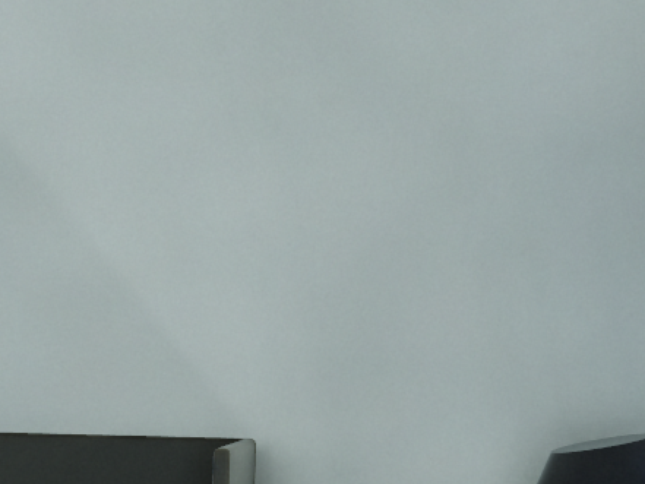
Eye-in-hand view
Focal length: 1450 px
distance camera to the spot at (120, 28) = 30 cm.
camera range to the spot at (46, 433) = 29 cm.
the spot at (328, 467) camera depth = 29 cm.
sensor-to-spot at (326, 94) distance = 30 cm.
